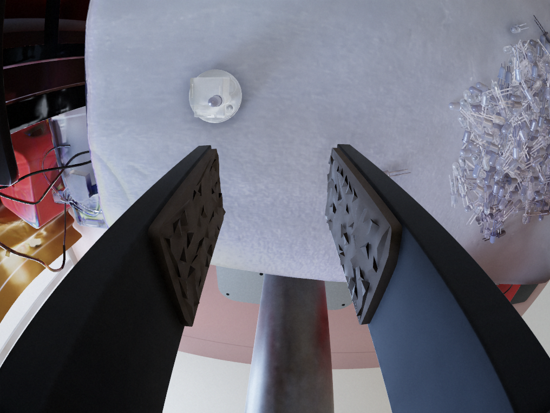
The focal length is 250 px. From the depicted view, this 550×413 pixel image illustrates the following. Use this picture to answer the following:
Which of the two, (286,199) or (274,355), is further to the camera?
(274,355)

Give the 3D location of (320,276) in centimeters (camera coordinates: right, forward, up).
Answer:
(3.5, 18.8, -5.3)

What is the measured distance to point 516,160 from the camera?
11.4 centimetres

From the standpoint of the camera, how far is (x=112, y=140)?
0.143 m

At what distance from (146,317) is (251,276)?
805 mm

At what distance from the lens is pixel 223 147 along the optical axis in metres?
0.142

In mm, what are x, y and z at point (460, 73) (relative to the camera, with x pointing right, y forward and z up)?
(111, 109, 79)

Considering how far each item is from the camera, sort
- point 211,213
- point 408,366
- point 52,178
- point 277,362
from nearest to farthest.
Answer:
point 408,366 < point 211,213 < point 277,362 < point 52,178

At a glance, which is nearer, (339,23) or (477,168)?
(339,23)

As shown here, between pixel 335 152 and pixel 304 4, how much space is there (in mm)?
94

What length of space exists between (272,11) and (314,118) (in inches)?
2.52

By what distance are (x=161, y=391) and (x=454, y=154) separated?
18.1 cm

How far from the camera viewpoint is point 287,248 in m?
0.175

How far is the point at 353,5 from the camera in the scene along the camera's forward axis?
3.92 inches

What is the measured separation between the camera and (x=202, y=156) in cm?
6.6

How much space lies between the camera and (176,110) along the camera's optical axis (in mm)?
132

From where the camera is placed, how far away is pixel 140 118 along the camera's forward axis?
5.33 inches
